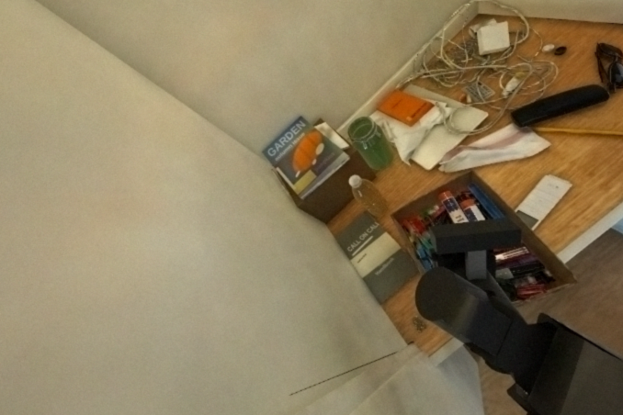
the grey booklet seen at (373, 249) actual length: 21 centimeters.
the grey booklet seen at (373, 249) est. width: 13 centimeters.
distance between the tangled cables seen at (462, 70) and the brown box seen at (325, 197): 55 centimeters.
